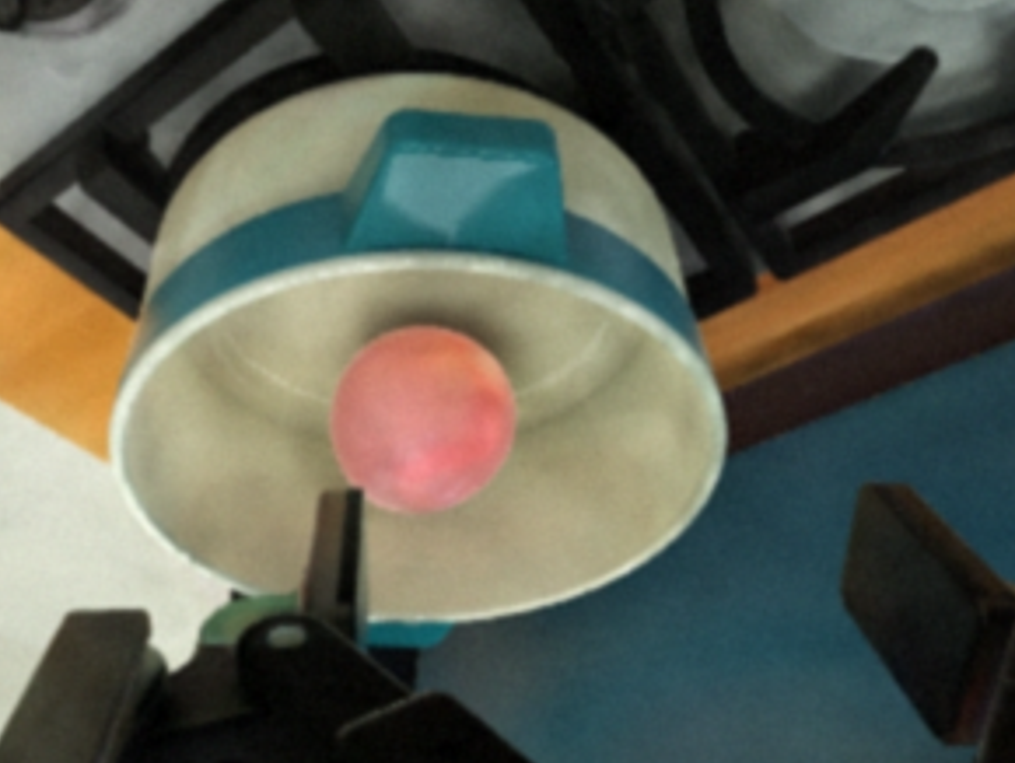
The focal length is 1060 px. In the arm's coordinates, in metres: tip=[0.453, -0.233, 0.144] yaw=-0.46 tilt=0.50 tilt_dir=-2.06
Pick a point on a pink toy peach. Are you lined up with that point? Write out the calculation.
Pink toy peach: pixel (407, 418)
Spot straight below the gripper: (555, 162)
Error right in the picture ≈ -0.031 m
Error up in the picture ≈ -0.040 m
Picture right, in the arm's axes = (cos(yaw), sin(yaw)) = (cos(-0.46), sin(-0.46)) = (0.896, -0.444)
Picture up, in the arm's axes = (-sin(yaw), cos(yaw)) = (0.444, 0.896)
Move = error right * picture right + error up * picture up = -0.031 * (0.896, -0.444) + (-0.040) * (0.444, 0.896) = (-0.046, -0.022) m
Target = tip + move = (0.453, -0.233) + (-0.046, -0.022) = (0.407, -0.255) m
Length of the move = sqrt((-0.046)^2 + (-0.022)^2) = 0.051 m
Lined up (within 0.02 m)? 0.051 >= 0.02, so no
